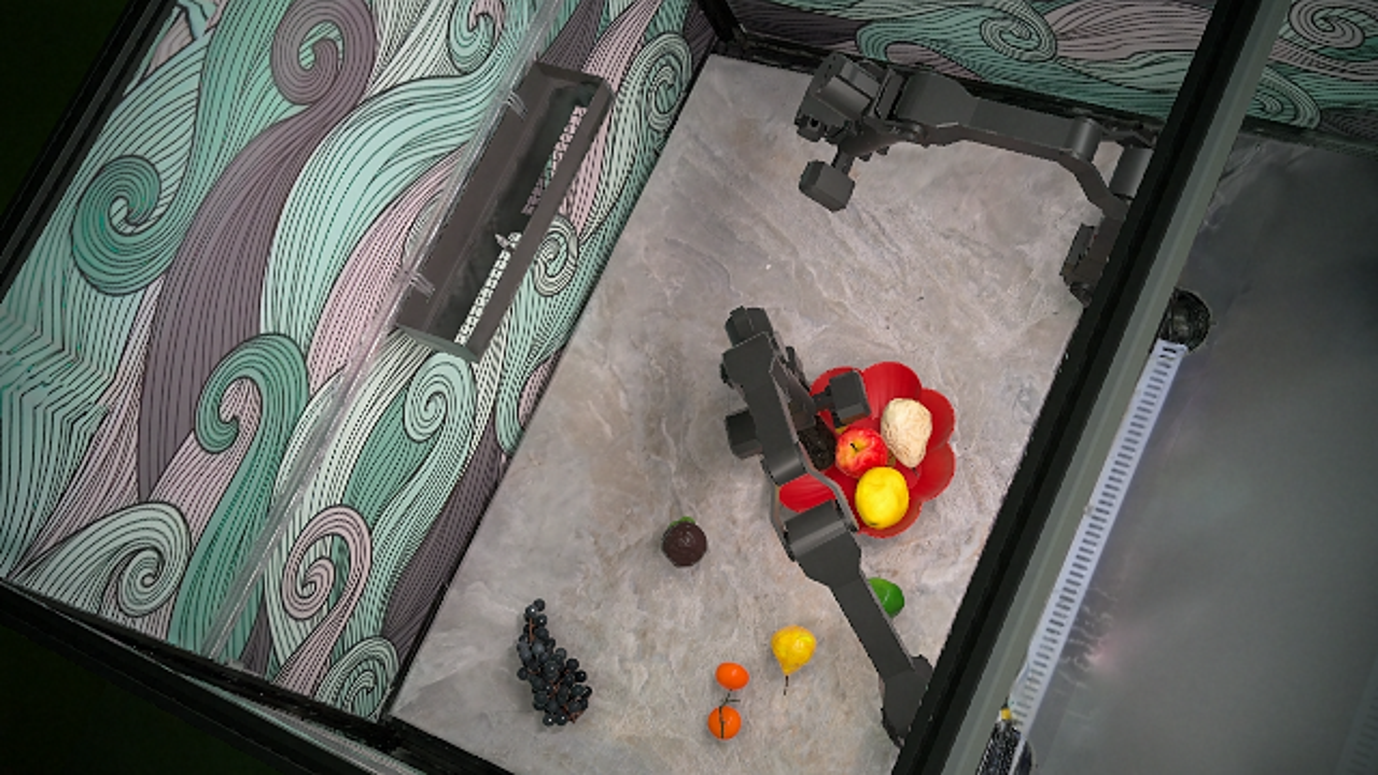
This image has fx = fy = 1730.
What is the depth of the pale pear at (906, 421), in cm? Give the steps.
Physical size ~ 7.6 cm
Edge pixels: (897, 456), (912, 400)
Apparent size = sqrt((912 - 897)**2 + (456 - 400)**2) = 58 px
Distance = focal length * physical size / apparent size = 1730 * 7.6 / 58 = 226.7 cm
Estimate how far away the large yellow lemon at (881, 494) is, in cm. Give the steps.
Physical size ~ 8.0 cm
Edge pixels: (881, 467), (881, 529)
Apparent size = 529 - 467 = 62 px
Distance = focal length * physical size / apparent size = 1730 * 8.0 / 62 = 223.2 cm
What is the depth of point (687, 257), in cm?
253.7
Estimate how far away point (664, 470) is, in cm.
241.3
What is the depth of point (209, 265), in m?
1.939
